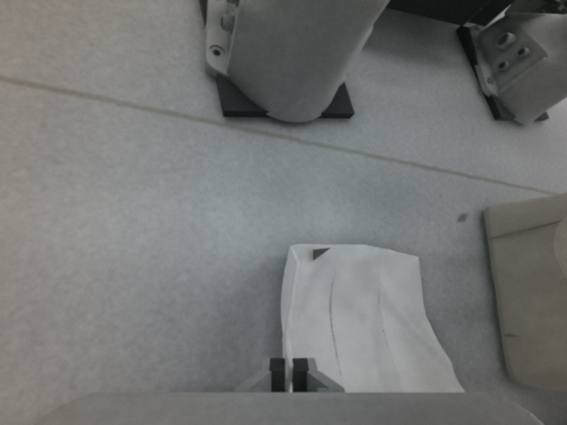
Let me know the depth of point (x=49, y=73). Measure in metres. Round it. 0.24 m
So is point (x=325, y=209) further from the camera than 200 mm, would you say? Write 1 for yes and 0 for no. 1
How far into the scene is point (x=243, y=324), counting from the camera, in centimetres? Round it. 24 cm
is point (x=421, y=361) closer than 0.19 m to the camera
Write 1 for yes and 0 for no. 0
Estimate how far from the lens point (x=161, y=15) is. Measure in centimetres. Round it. 30 cm
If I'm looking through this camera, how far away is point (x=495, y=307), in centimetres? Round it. 36 cm
